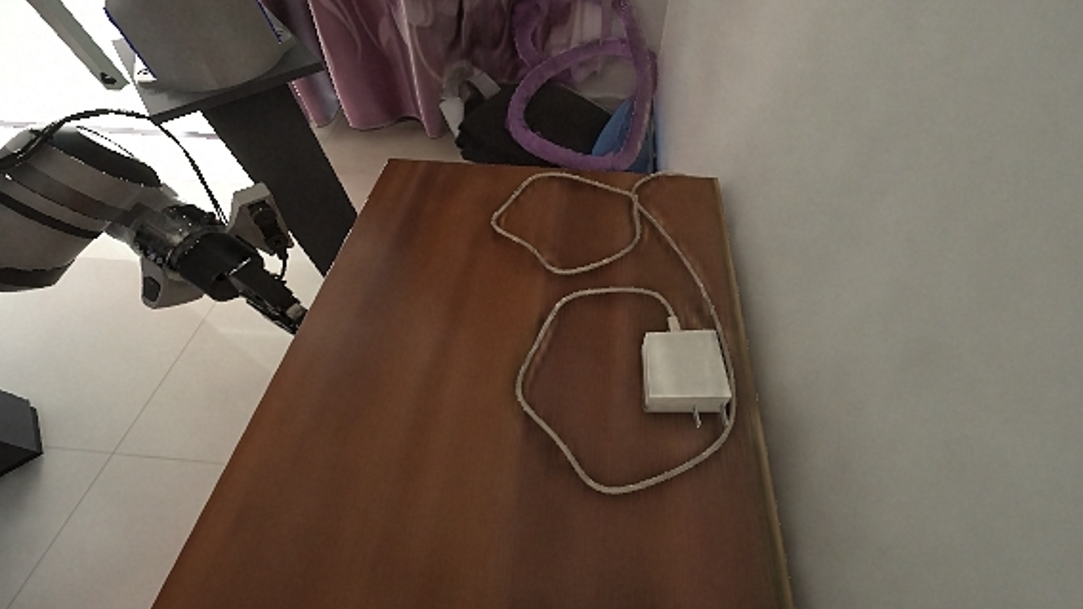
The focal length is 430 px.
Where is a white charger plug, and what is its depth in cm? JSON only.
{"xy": [688, 380], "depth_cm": 30.9}
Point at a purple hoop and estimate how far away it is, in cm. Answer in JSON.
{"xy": [644, 100], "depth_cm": 99.9}
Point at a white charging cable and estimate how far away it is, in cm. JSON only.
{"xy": [644, 483], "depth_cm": 28.7}
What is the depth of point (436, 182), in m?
0.47
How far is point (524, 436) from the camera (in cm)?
31.2
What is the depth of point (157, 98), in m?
0.51
